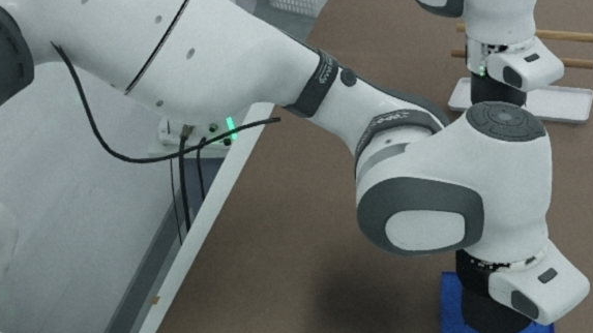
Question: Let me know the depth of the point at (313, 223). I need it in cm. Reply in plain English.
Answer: Close to 126.0 cm.

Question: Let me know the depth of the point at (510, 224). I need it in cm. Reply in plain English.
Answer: Close to 72.0 cm.

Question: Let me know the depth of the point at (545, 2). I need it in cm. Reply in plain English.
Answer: Close to 177.2 cm.

